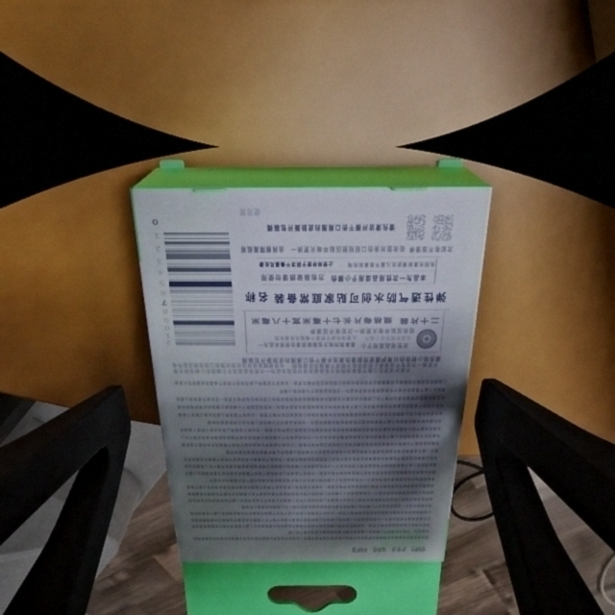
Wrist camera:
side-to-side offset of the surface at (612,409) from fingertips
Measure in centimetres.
Right by 8.7 cm.
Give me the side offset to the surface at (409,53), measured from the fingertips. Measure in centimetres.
Right by 2.3 cm.
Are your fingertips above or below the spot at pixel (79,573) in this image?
Above.
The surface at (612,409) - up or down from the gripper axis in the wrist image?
Down.
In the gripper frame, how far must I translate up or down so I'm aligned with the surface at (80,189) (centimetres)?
Up by 4.5 cm.
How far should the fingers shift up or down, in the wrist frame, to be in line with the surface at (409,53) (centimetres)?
Up by 7.4 cm.
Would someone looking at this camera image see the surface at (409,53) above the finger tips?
Yes.
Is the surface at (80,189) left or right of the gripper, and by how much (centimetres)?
Left by 5.2 cm.
